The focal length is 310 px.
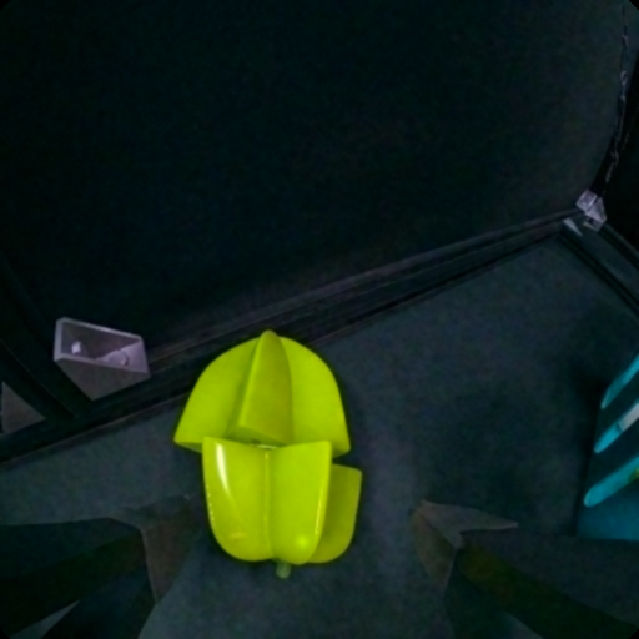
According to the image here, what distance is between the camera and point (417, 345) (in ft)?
0.501

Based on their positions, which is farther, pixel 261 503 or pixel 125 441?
pixel 125 441

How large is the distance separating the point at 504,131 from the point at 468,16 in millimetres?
82

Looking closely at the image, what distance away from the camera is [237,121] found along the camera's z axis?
3.03 inches

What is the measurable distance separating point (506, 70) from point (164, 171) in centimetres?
17.2

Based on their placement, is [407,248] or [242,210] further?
[407,248]

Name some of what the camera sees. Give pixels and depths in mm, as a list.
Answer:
- yellow-green toy (296,484): 65 mm

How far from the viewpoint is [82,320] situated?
0.092m

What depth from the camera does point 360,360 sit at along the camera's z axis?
14.4cm

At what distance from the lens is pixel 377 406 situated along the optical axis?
0.129 meters

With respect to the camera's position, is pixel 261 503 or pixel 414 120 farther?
pixel 414 120

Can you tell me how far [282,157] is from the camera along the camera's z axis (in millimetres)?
94

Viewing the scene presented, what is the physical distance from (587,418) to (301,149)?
0.202 meters

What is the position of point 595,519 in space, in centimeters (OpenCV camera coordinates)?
(11.5, 8.3, 7.0)

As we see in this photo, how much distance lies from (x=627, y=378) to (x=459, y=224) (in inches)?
6.17

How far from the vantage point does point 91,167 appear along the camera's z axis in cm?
6.2

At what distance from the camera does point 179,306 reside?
11.8 centimetres

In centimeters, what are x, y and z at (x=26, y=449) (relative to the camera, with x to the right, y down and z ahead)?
(-13.6, 6.1, 8.7)
